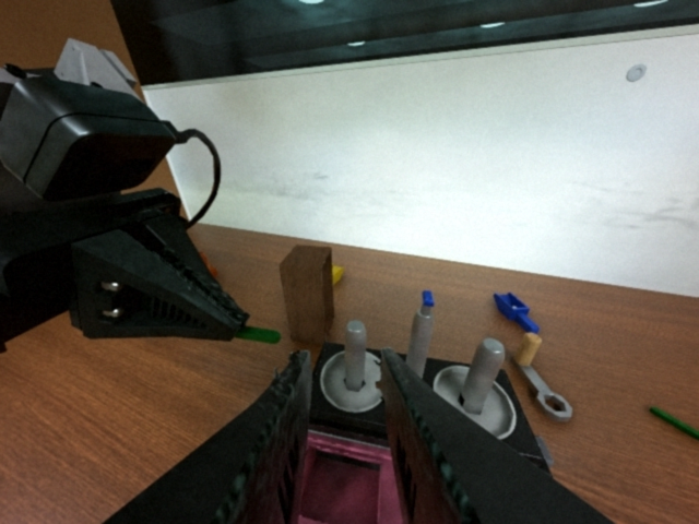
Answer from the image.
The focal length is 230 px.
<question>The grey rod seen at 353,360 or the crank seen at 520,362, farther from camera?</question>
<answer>crank</answer>
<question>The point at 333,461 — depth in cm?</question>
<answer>14.5</answer>
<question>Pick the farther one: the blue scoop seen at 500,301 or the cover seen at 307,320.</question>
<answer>blue scoop</answer>
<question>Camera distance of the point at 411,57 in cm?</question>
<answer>44.9</answer>
